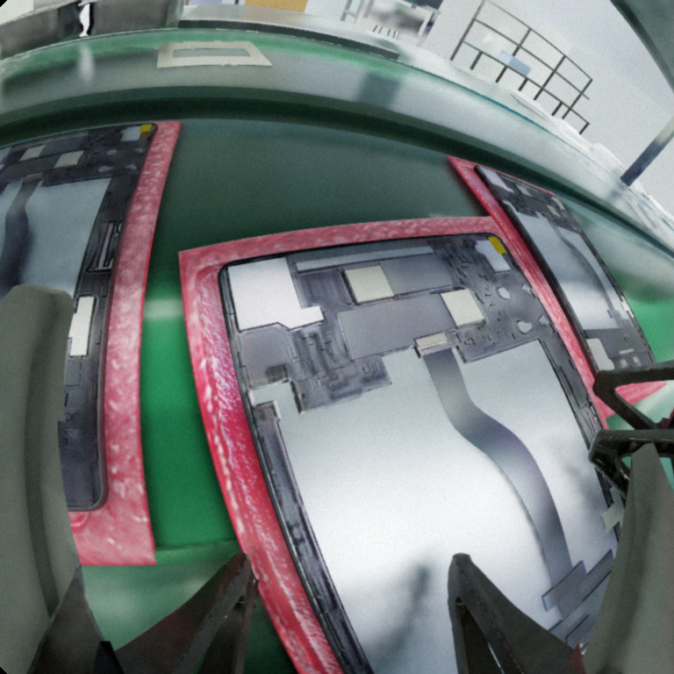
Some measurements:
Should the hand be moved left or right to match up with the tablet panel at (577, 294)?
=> The lateral correction needed for the tablet panel at (577, 294) is to the right.
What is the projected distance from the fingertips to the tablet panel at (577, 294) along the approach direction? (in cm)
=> Ignoring sideways offset, the tablet panel at (577, 294) is ahead of the fingertips along the gripper's axis by 18.3 cm.
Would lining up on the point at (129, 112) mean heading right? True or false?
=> False
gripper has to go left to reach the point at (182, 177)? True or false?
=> True
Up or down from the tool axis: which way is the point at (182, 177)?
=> For pointing at the point at (182, 177), the required vertical shift in the gripper's own frame is up.
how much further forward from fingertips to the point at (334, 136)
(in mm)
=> Ignoring sideways offset, the point at (334, 136) is ahead of the fingertips along the gripper's axis by 236 mm.
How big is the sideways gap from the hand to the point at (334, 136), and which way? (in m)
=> The lateral move that lines the hand up with the point at (334, 136) is 0.016 m left.
